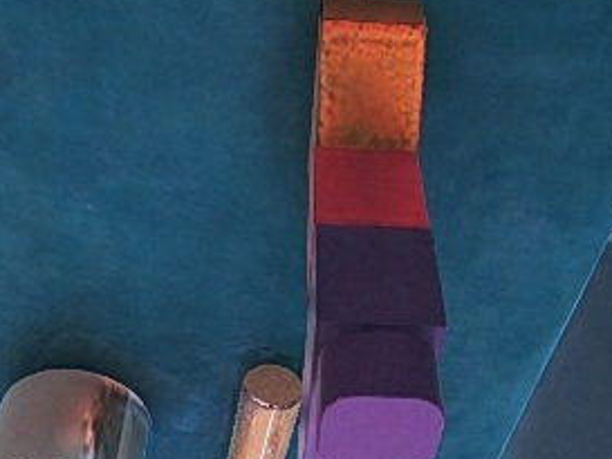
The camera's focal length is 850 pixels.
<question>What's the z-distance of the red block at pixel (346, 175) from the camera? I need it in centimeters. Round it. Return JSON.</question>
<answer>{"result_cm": 25}</answer>
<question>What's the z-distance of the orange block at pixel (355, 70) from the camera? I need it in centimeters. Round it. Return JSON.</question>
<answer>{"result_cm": 26}</answer>
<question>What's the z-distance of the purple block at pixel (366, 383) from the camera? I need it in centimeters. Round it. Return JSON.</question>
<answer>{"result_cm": 19}</answer>
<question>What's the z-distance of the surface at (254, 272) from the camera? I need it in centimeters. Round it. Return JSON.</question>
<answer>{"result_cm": 34}</answer>
